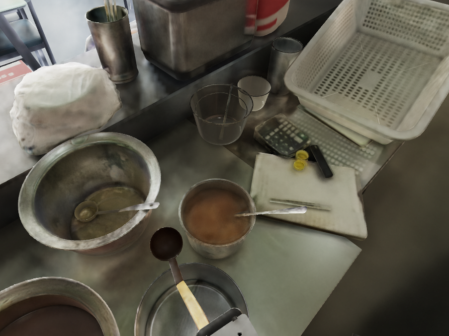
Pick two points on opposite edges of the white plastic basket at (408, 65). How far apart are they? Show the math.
Actual size ~ 39.2 cm
Edges: (326, 21), (445, 96)
Apparent size = sqrt((445 - 326)**2 + (96 - 21)**2) = 141 px
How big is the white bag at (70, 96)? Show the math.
Actual size ~ 23.3 cm
Edges: (12, 124), (110, 78)
Apparent size = sqrt((110 - 12)**2 + (124 - 78)**2) = 108 px
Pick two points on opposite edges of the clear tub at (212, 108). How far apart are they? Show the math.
Actual size ~ 16.8 cm
Edges: (195, 122), (253, 102)
Apparent size = sqrt((253 - 195)**2 + (122 - 102)**2) = 61 px
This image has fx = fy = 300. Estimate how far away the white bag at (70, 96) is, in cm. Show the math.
Depth = focal length * actual size / apparent size = 300 * 23.3 / 108 = 64.7 cm
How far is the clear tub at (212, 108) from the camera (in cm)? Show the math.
Depth = focal length * actual size / apparent size = 300 * 16.8 / 61 = 82.6 cm
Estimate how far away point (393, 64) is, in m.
0.96
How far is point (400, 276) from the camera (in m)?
1.39
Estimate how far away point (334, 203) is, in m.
0.71
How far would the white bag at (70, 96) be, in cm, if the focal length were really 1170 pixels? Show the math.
Depth = focal length * actual size / apparent size = 1170 * 23.3 / 108 = 252.4 cm
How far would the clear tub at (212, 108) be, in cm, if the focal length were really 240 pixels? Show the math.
Depth = focal length * actual size / apparent size = 240 * 16.8 / 61 = 66.1 cm
